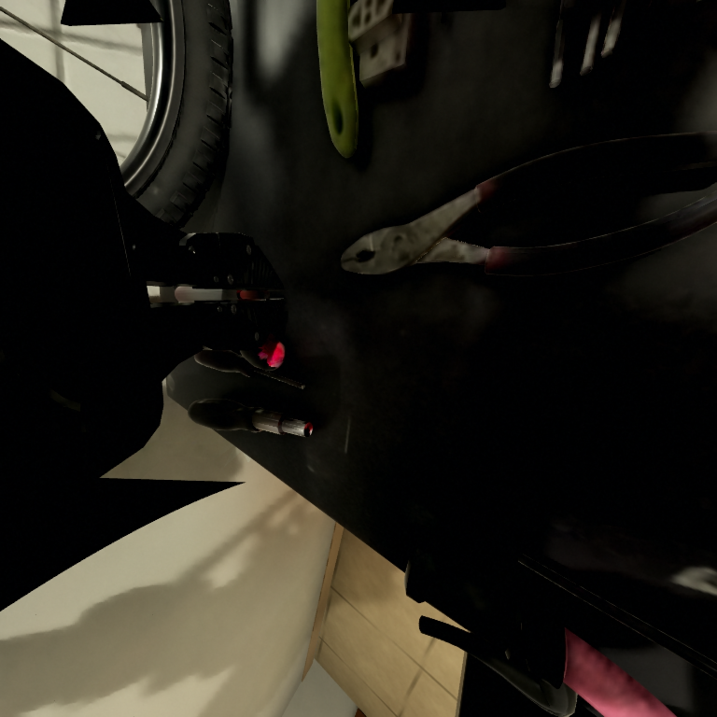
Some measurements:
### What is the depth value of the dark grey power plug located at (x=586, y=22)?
around 9.8 centimetres

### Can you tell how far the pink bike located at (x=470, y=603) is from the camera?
around 15.5 centimetres

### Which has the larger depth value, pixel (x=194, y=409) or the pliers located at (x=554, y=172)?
pixel (x=194, y=409)

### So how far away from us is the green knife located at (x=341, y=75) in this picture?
around 14.3 centimetres

